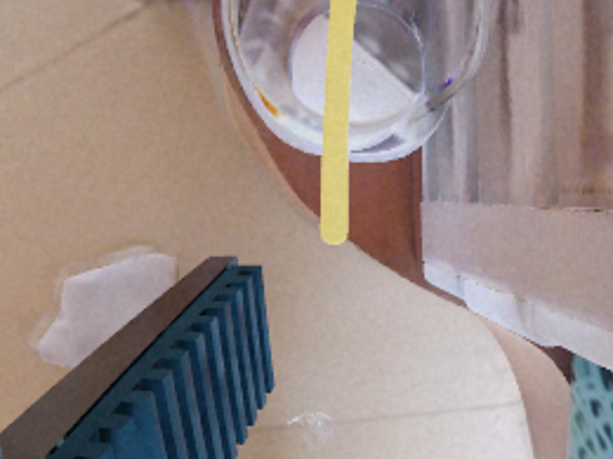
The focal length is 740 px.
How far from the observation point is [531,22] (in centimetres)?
21.6

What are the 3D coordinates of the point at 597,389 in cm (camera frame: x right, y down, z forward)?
(14.5, 8.1, 34.3)

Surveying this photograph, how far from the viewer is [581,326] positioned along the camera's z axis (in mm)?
191

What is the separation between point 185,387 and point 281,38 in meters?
0.24

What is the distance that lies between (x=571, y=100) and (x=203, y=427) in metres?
0.17

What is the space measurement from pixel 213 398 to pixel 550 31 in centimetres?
18.0

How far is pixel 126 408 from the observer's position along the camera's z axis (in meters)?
0.06

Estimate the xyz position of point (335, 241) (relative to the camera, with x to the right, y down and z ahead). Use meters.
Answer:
(0.011, 0.005, 0.284)

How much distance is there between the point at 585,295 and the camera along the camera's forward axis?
0.18 m

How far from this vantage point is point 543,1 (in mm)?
210

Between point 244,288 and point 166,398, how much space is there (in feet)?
0.08

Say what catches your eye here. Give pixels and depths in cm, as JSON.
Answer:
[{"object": "yellow stick", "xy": [331, 196], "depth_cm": 28.4}]

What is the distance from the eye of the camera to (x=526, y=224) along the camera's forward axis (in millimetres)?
226

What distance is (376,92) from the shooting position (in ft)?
0.96

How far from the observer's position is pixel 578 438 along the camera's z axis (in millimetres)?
367
